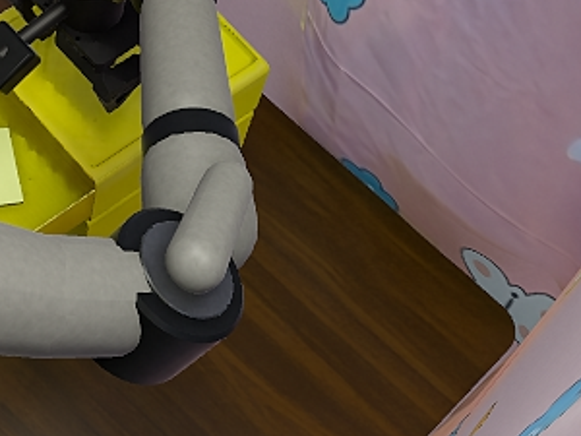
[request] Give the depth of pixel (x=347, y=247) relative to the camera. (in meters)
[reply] Around 1.41 m.
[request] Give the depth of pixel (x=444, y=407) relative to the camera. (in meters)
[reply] Around 1.34 m.
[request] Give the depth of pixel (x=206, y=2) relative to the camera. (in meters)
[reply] Around 0.91 m.
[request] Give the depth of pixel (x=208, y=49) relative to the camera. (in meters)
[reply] Around 0.88 m.
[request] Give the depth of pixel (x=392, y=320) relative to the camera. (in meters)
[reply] Around 1.38 m.
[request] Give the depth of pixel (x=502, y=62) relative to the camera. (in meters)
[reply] Around 1.18 m.
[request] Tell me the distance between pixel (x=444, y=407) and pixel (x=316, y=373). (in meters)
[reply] Around 0.13 m.
